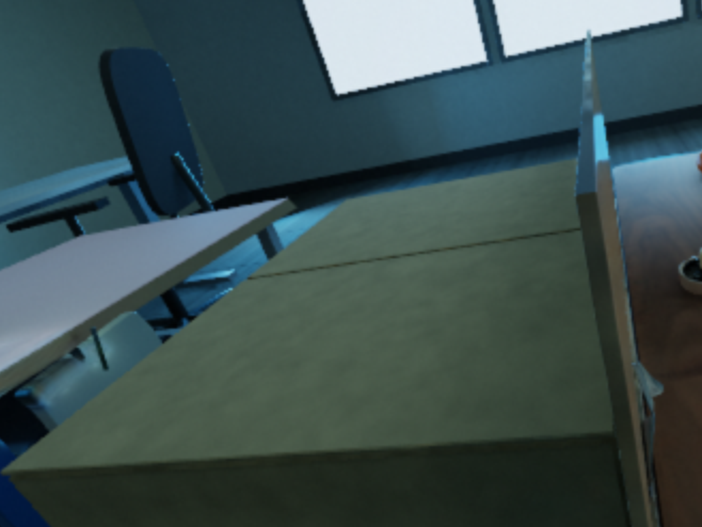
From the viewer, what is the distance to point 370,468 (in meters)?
0.277

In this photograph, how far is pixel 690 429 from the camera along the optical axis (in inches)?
8.29

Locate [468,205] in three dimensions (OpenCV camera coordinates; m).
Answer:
(0.150, -0.066, 0.579)

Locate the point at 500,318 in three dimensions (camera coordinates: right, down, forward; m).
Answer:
(0.108, 0.040, 0.330)

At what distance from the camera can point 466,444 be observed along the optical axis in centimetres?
24.3

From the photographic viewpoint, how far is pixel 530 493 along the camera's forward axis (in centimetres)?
24.2

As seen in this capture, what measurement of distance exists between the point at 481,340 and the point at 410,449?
90mm

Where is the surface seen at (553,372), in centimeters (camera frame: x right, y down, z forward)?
(11.7, 6.3, 25.8)

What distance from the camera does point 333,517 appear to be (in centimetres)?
30.9

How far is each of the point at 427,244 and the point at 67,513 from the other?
325 mm

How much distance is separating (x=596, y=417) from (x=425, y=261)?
268 mm

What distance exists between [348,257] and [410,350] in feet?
0.744

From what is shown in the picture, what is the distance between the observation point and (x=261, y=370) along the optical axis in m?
0.396

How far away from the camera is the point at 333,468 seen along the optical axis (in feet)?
0.945

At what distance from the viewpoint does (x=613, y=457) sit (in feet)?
0.690

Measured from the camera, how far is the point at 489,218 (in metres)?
0.515

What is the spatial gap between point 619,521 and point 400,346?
17.4 centimetres
